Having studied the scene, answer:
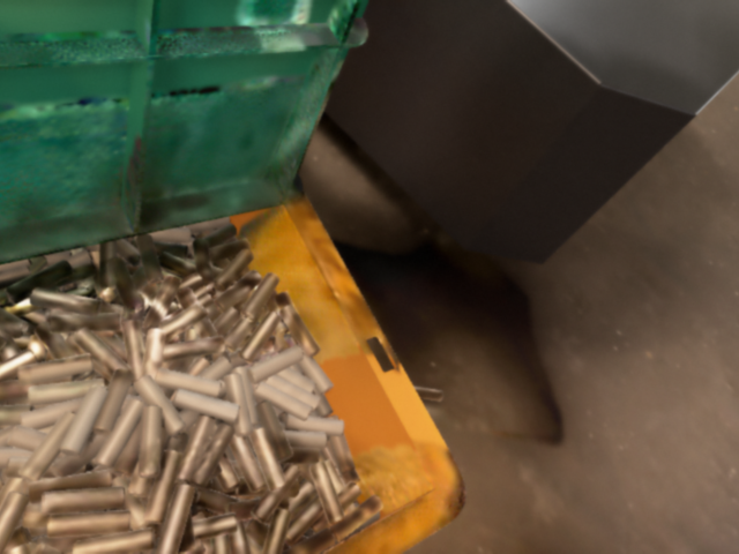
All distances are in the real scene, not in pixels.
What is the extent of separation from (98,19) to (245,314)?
183 mm

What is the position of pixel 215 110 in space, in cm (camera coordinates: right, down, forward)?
(-7.3, -7.9, 30.3)

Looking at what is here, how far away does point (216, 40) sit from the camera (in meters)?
0.26

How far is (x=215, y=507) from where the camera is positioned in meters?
0.33

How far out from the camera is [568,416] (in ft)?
1.94

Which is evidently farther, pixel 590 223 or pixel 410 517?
pixel 590 223

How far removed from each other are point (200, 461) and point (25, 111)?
0.18m

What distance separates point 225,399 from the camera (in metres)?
0.35

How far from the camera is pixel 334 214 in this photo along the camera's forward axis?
0.62 metres

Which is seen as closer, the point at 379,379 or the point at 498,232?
the point at 379,379

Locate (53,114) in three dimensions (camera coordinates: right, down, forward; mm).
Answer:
(-127, -65, 261)

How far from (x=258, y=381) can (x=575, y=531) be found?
33.7 cm

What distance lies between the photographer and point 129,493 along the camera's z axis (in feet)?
0.98

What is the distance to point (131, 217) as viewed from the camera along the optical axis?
322 millimetres

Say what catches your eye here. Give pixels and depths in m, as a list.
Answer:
- metal pin [183, 503]: 0.302 m

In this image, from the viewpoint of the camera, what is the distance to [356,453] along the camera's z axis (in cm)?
37.1

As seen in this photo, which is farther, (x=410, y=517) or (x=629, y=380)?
(x=629, y=380)

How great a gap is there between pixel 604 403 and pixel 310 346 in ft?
1.22
